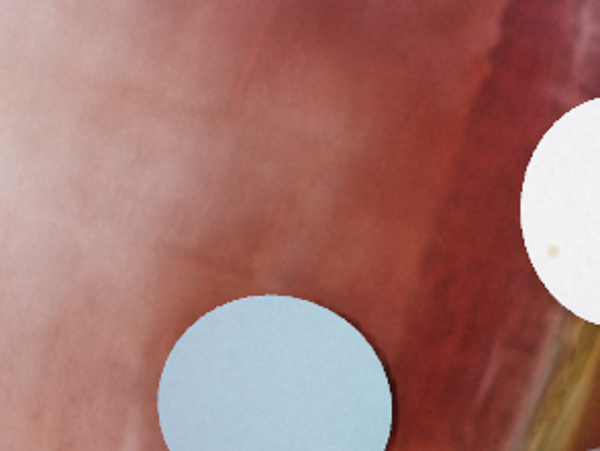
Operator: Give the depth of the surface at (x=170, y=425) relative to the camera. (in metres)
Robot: Close to 0.135 metres.
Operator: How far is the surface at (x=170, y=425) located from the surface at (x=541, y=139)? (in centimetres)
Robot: Roughly 10.3 centimetres in a straight line.
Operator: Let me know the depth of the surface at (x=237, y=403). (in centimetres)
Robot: Looks like 13.4 centimetres.
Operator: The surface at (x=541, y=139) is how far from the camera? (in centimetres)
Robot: It's about 12.8 centimetres away.
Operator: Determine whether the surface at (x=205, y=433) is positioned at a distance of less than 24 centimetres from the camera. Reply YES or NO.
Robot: YES
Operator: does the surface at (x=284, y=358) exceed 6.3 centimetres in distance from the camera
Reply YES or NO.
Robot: YES
